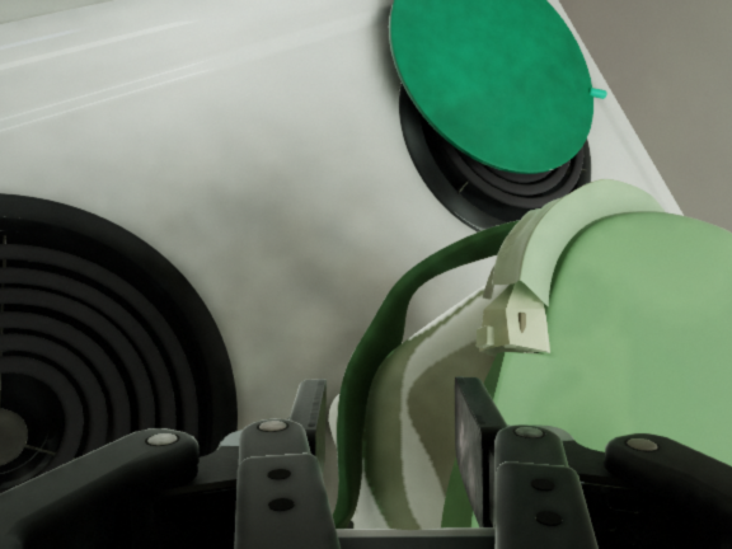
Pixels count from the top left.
(1) Report the point-to-point distance between the green round burner cover at pixel <491, 90> and point <370, 403>. In m, please. Tell me briefly.
Solution: Straight line: 0.290 meters.
(2) Work out how far point <13, 272> is from point <253, 473>. In m, please. Tell me briefly.
Solution: roughly 0.315 meters
(3) Measure how far point <445, 277> and point <306, 158> are from each other. In m, please. Tell me briefly.
Solution: Approximately 0.133 meters.
(4) Camera-wise, the green round burner cover at pixel <491, 90> or point <347, 341>, which is closer? Tell me briefly.
Solution: Point <347, 341> is in front.
(5) depth of point <445, 277>
In m, please. Tell me briefly.
Solution: Somewhere near 0.486 meters.
